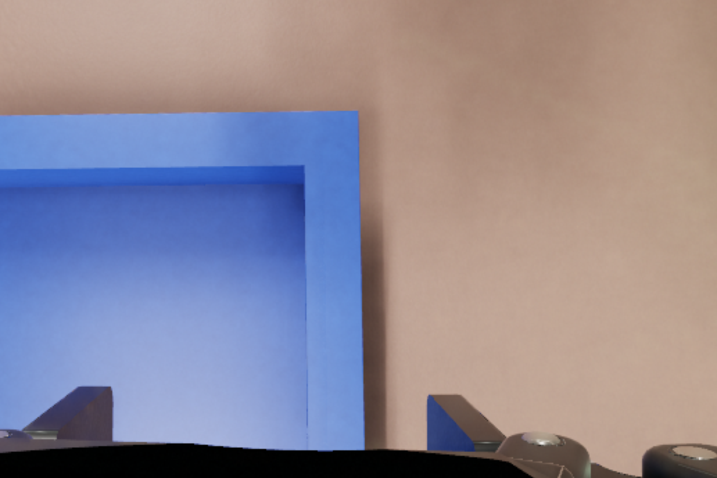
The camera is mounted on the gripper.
### am i left of the surface at 405,441
Yes or no?
yes

### how far do I still have to push forward to be even with the surface at 405,441
about 189 millimeters

### how far do the fingers have to go forward to get to the surface at 278,201
about 186 millimeters

